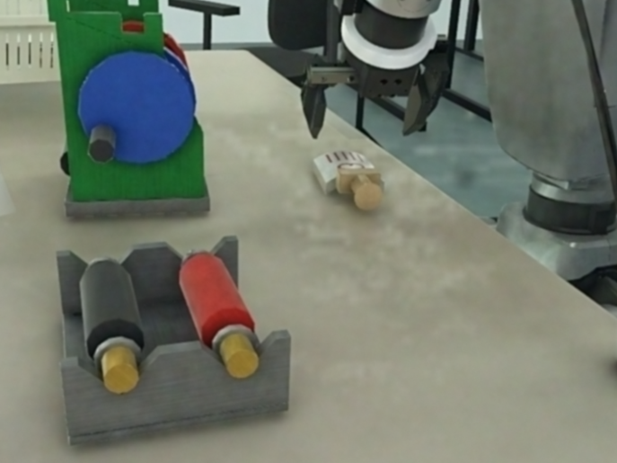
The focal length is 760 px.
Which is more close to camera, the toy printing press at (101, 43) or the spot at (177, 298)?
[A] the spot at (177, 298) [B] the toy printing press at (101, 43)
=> A
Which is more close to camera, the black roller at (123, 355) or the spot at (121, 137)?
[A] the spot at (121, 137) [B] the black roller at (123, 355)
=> B
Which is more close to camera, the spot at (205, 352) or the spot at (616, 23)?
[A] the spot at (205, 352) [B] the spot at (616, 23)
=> A
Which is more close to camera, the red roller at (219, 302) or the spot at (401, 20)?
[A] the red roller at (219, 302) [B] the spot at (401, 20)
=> A
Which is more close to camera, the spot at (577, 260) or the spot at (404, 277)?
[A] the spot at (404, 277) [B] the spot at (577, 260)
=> A
